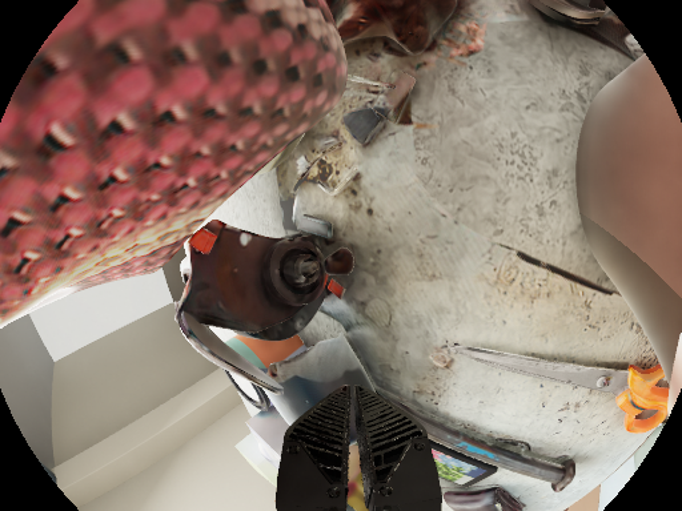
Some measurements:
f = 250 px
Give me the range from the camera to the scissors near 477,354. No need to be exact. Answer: 16 cm
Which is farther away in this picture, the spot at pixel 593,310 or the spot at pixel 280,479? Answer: the spot at pixel 593,310
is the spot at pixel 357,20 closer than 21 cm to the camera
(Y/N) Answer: Y
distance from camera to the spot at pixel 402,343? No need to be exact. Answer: 20 cm
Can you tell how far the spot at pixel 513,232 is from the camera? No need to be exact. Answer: 12 cm
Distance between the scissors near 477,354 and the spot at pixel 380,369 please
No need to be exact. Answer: 10 cm
